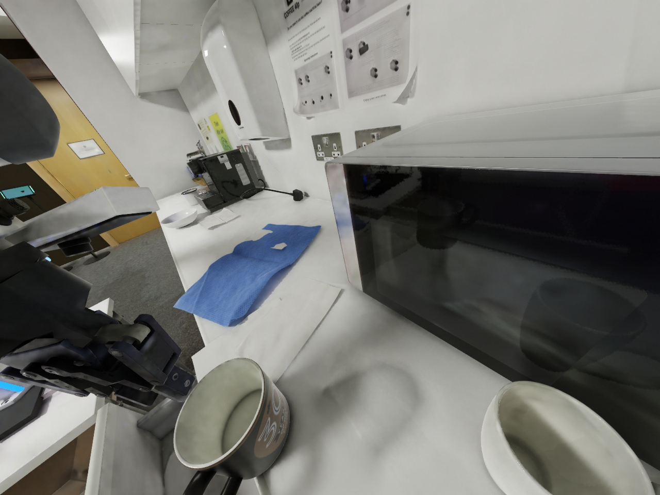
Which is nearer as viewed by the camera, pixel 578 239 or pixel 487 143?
pixel 578 239

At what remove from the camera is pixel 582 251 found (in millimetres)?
128

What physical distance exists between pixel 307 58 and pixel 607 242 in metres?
0.722

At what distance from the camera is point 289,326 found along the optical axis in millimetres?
365

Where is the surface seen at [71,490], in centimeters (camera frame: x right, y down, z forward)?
(-68.5, 64.4, 52.1)

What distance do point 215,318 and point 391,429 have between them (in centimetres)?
36.9

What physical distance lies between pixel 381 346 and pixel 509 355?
15.1cm

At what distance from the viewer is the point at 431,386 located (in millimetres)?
251

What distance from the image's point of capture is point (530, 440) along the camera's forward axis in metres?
0.186

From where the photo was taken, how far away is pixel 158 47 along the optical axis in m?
0.827

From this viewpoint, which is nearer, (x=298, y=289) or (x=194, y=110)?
(x=298, y=289)

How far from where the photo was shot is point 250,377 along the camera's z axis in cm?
25.9

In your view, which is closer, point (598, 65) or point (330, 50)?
point (598, 65)

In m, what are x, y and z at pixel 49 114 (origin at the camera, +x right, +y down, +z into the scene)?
(-0.251, -0.119, 0.175)

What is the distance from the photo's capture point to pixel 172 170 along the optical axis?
5.241ft

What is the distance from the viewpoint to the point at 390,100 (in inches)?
17.82

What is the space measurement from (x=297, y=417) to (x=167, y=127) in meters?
2.072
